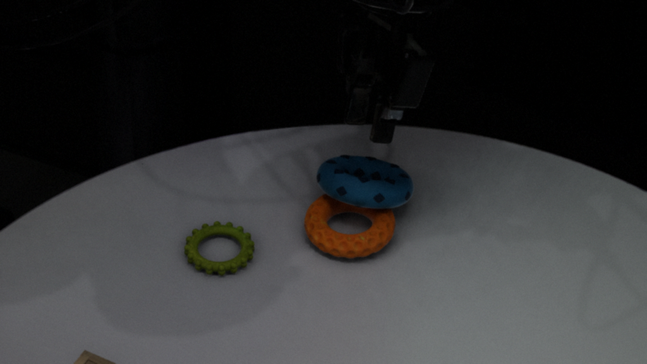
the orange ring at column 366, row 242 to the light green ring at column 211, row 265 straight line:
0.15 meters.
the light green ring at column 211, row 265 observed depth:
2.33 meters.
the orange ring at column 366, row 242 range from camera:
2.34 meters.
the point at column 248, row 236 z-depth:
2.36 meters.
